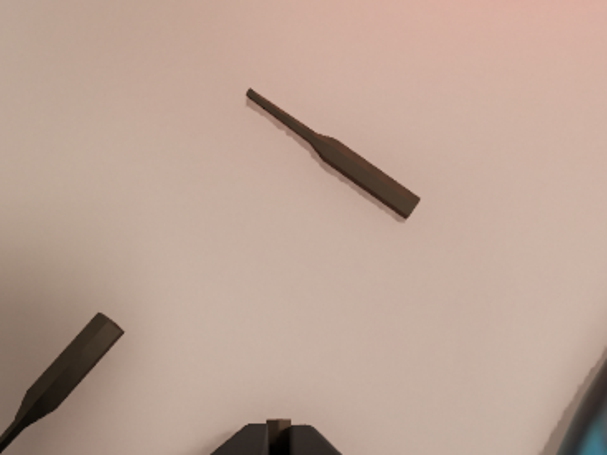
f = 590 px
* **the spot at x=199, y=111 camera depth (cm):** 9.6
* **the spot at x=574, y=356 to the spot at x=199, y=111 dist (cm):** 7.0
* **the spot at x=156, y=340 depth (from camera) (cm):** 8.8
